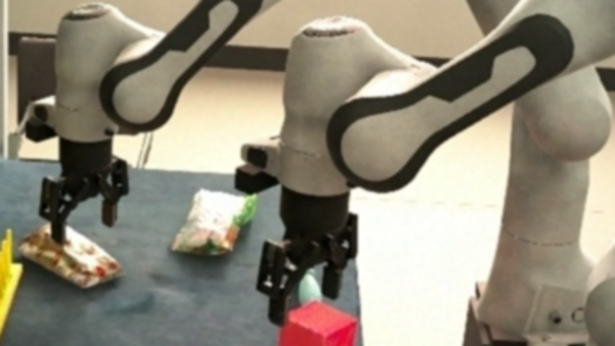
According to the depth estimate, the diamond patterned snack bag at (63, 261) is 2.07 m from the camera.
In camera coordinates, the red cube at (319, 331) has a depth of 1.75 m.
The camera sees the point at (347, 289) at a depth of 2.14 m.
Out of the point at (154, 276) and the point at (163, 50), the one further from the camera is the point at (154, 276).
